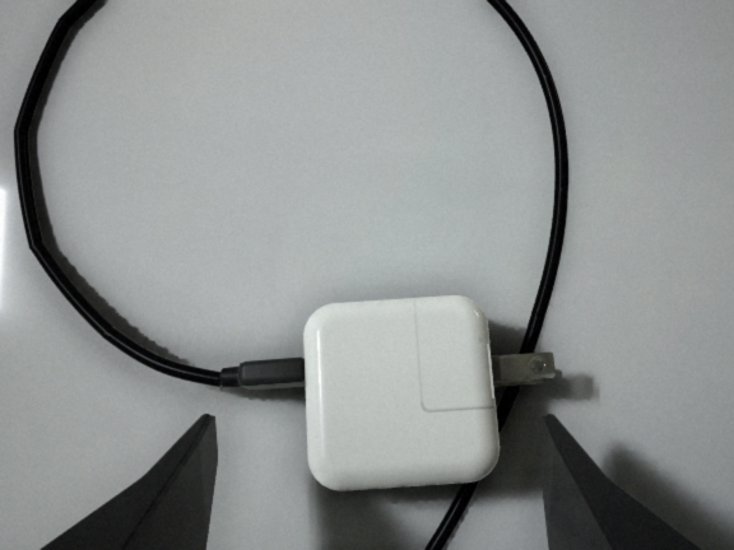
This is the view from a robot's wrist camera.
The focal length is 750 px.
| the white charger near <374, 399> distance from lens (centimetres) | 18 |
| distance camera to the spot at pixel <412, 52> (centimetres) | 22 |
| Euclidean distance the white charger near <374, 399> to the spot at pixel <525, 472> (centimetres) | 5 |
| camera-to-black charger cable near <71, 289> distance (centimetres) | 20 |
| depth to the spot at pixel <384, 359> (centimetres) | 18 |
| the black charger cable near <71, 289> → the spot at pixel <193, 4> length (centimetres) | 9 |
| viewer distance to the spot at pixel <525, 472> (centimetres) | 20 |
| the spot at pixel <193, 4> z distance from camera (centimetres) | 23 |
